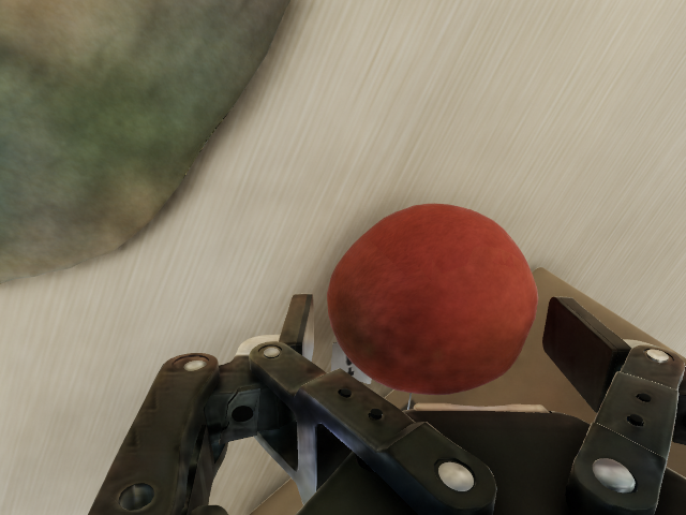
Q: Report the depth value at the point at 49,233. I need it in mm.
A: 145 mm.
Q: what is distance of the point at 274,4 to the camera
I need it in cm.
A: 13.2 cm.
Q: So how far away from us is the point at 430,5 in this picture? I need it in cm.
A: 15.7 cm.
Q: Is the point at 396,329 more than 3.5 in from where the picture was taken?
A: Yep.
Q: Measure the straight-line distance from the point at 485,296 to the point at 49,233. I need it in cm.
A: 14.6 cm.
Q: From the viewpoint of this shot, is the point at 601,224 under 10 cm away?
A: Nope.
